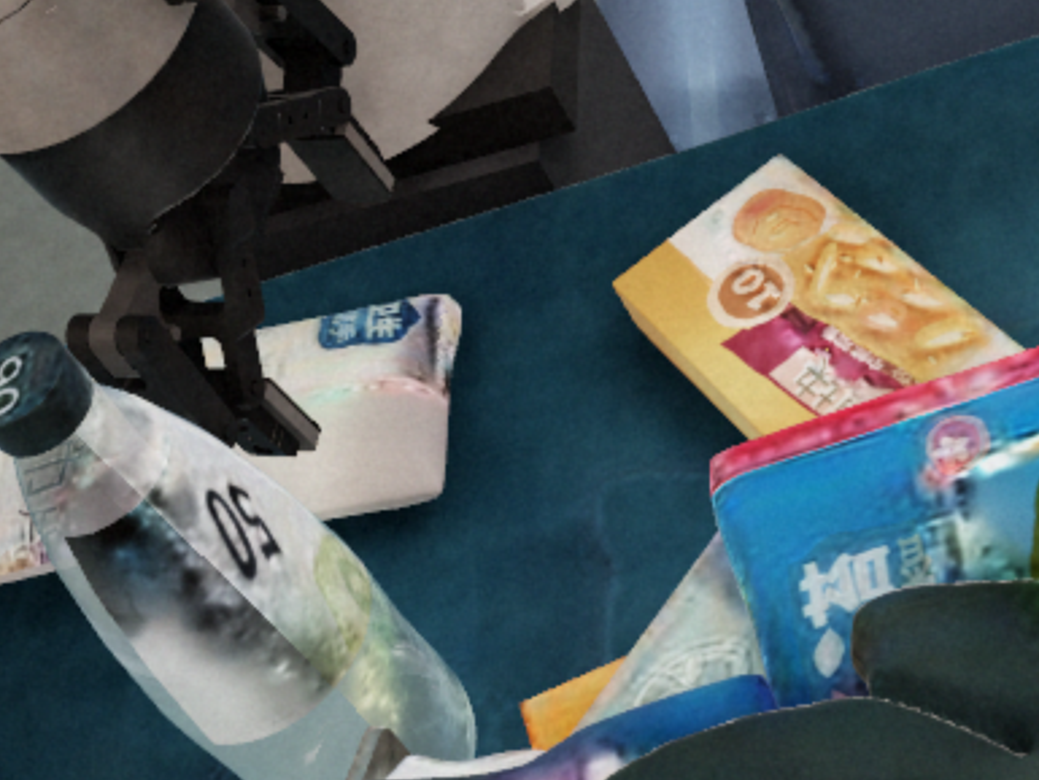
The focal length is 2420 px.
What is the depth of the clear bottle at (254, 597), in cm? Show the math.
True size ≈ 6.5 cm
Opposite edges: (148, 693), (331, 529)
Apparent size = √((331 - 148)² + (693 - 529)²) = 246 px
Depth = focal length · true size / apparent size = 2420 · 6.5 / 246 = 63.9 cm
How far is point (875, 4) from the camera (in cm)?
100.3
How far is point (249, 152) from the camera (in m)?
0.717
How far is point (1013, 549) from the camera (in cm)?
58.5
